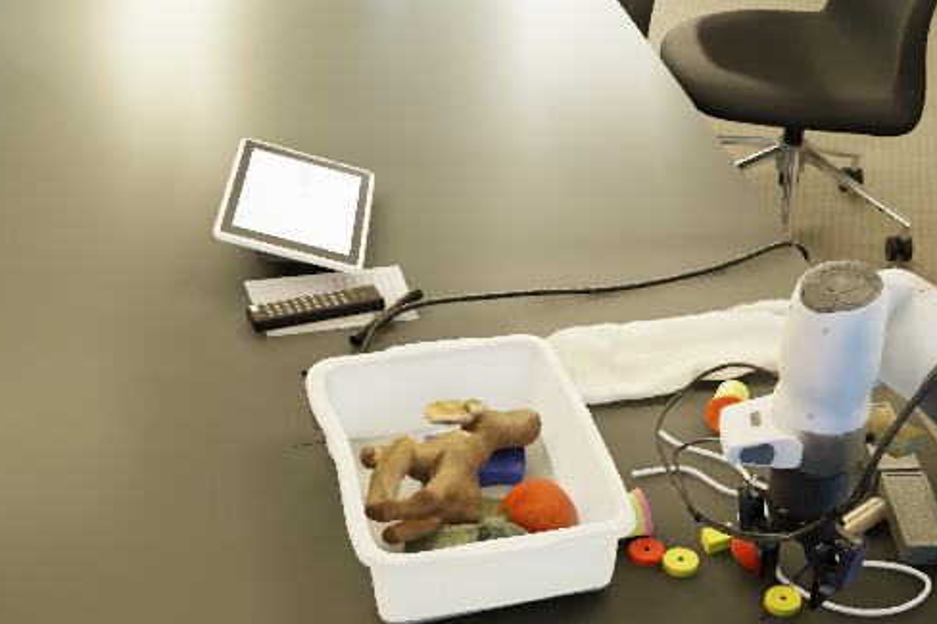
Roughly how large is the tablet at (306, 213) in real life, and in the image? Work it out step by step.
Real size: about 18.0 cm
Opposite edges: (226, 191), (366, 230)
Apparent size = sqrt((366 - 226)^2 + (230 - 191)^2) = 145 px
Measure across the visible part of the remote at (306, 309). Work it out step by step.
Real size: about 16.6 cm
Opposite edges: (248, 320), (383, 296)
Apparent size = sqrt((383 - 248)^2 + (320 - 296)^2) = 137 px
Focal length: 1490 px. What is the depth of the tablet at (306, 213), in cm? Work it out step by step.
Depth = focal length * real size / apparent size = 1490 * 18.0 / 145 = 185.0 cm
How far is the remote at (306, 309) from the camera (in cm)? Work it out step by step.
Depth = focal length * real size / apparent size = 1490 * 16.6 / 137 = 180.5 cm
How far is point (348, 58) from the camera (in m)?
2.46
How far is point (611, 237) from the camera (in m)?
2.05
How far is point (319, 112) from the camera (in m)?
2.30
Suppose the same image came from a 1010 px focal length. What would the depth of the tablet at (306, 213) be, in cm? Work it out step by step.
Depth = focal length * real size / apparent size = 1010 * 18.0 / 145 = 125.4 cm
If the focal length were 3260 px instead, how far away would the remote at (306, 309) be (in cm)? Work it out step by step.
Depth = focal length * real size / apparent size = 3260 * 16.6 / 137 = 395.0 cm
